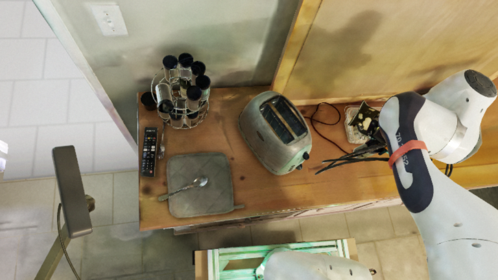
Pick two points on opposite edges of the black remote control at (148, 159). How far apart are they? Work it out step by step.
Actual span ≈ 17.5 cm
Opposite edges: (147, 177), (151, 127)
Span in pixels = √((151 − 147)² + (177 − 127)²) = 50 px
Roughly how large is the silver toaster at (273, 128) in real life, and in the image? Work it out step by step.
Actual span ≈ 28.7 cm
Opposite edges: (252, 98), (302, 168)
Span in pixels = √((302 − 252)² + (168 − 98)²) = 86 px
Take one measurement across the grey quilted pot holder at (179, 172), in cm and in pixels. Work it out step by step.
Actual span ≈ 21.2 cm
Opposite edges: (201, 152), (207, 215)
Span in pixels = √((207 − 201)² + (215 − 152)²) = 63 px
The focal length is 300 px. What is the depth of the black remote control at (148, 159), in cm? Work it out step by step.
Distance = focal length × actual span ÷ span in pixels = 300 × 17.5 ÷ 50 = 105.0 cm
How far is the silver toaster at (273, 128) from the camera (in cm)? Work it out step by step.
Distance = focal length × actual span ÷ span in pixels = 300 × 28.7 ÷ 86 = 100.1 cm
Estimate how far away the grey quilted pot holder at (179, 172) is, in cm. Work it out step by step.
Distance = focal length × actual span ÷ span in pixels = 300 × 21.2 ÷ 63 = 101.0 cm
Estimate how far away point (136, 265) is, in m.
1.667
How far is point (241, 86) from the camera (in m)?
1.196
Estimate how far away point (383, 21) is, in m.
0.798
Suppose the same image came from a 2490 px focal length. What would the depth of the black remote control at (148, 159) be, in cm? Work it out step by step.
Distance = focal length × actual span ÷ span in pixels = 2490 × 17.5 ÷ 50 = 871.5 cm
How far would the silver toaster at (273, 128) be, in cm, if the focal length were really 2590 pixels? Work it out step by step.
Distance = focal length × actual span ÷ span in pixels = 2590 × 28.7 ÷ 86 = 864.3 cm
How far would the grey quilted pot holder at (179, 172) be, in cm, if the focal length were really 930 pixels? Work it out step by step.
Distance = focal length × actual span ÷ span in pixels = 930 × 21.2 ÷ 63 = 313.0 cm
